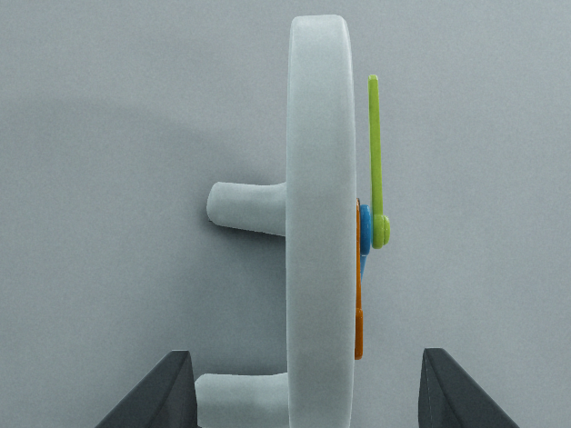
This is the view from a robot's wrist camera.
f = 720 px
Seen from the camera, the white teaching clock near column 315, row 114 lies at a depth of 4.7 inches.
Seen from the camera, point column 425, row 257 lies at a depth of 8.6 inches.
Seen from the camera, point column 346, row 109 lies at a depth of 4.7 inches.
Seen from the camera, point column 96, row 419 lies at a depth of 6.6 inches.
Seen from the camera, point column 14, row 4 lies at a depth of 8.8 inches.
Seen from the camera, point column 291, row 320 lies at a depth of 4.6 inches.
